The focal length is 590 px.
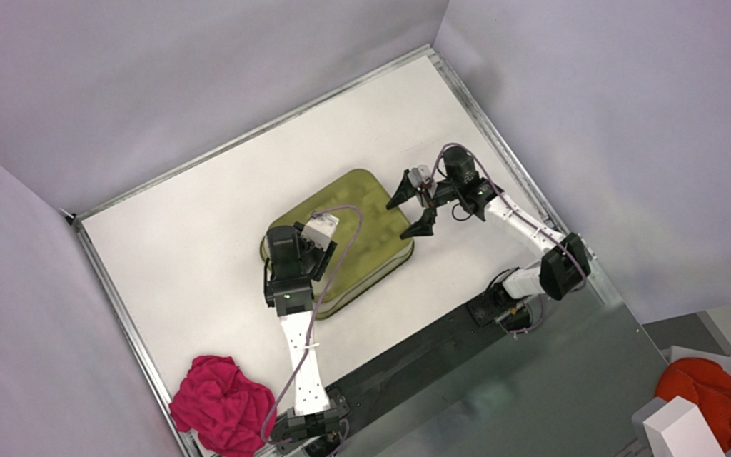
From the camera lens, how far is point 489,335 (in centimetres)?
159.7

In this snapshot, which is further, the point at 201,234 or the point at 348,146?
the point at 348,146

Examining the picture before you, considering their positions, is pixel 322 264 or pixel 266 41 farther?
pixel 266 41

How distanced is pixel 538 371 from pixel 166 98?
3.838ft

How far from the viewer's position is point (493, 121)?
5.949 ft

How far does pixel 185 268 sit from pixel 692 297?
1280 mm

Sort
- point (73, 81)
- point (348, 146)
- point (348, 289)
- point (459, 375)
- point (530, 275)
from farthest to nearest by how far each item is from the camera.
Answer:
1. point (348, 146)
2. point (459, 375)
3. point (348, 289)
4. point (530, 275)
5. point (73, 81)

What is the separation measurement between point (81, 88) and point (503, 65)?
1058mm

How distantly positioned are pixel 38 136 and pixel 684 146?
1.332m

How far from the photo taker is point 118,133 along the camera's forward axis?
1.362 metres

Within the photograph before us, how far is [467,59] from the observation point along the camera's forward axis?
1765 mm

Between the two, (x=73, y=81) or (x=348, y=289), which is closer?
(x=73, y=81)

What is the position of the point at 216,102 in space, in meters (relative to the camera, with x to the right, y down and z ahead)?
(-0.374, -0.317, 1.479)

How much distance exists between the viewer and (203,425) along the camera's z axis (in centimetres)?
142.2

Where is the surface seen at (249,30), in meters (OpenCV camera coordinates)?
(-0.254, -0.434, 1.290)

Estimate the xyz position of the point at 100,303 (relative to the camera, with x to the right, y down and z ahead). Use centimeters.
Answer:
(-65.5, 18.6, 145.3)

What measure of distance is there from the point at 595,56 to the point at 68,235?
4.413 feet

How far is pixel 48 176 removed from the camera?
4.471ft

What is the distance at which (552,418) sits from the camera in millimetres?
1553

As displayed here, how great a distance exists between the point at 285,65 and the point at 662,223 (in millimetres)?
998

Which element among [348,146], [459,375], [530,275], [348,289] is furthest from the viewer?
[348,146]

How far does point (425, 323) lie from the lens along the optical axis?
1.597 m

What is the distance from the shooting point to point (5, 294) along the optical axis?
88.6 cm
